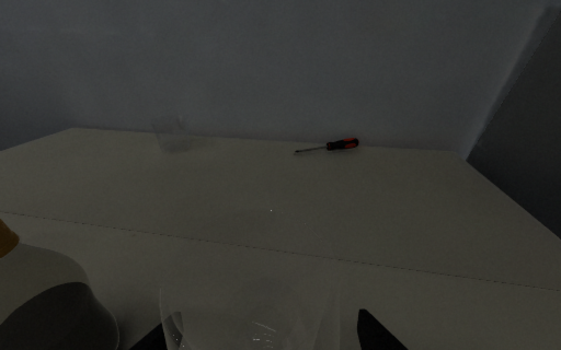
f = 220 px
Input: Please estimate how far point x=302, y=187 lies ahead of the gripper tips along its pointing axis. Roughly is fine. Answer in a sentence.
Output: Point x=302, y=187 lies ahead of the gripper tips, along the gripper axis, by 32 cm.
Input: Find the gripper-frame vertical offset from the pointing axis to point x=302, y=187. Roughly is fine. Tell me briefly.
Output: Shift 4 cm down.
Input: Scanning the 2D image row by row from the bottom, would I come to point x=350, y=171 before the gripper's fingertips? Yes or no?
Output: No.
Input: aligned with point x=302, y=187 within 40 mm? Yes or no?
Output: no
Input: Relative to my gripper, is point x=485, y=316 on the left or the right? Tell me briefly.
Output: To grasp point x=485, y=316, the jaws have to slide right.
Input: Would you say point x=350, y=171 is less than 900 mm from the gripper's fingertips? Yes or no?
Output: yes
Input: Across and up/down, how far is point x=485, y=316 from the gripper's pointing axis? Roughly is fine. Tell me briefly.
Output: Move the gripper 22 cm right and 10 cm down.
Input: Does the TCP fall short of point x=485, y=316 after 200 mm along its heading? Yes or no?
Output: no
